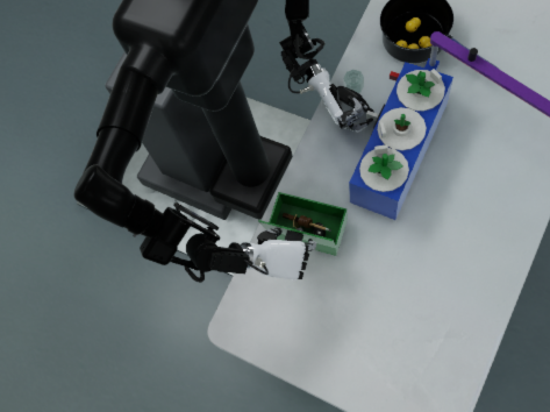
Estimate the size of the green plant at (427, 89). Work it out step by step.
Real size ≈ 10.6 cm
Endpoints: (396, 91), (445, 88)
Size in the image = √((445 − 396)² + (91 − 88)²) = 49 px
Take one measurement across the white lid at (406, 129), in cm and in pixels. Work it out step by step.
Real size ≈ 10.9 cm
Endpoints: (378, 129), (426, 129)
Size in the image = 426 − 378 = 48 px
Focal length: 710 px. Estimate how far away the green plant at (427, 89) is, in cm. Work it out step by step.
Distance = focal length × real size / size in the image = 710 × 10.6 / 49 = 153.6 cm
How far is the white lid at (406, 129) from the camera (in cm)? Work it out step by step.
Distance = focal length × real size / size in the image = 710 × 10.9 / 48 = 161.2 cm
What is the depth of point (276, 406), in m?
2.30
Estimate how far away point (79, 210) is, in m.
2.70
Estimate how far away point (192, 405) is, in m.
2.35
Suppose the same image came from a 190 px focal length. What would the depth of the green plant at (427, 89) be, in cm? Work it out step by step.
Distance = focal length × real size / size in the image = 190 × 10.6 / 49 = 41.1 cm
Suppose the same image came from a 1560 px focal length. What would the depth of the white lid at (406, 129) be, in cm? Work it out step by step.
Distance = focal length × real size / size in the image = 1560 × 10.9 / 48 = 354.2 cm
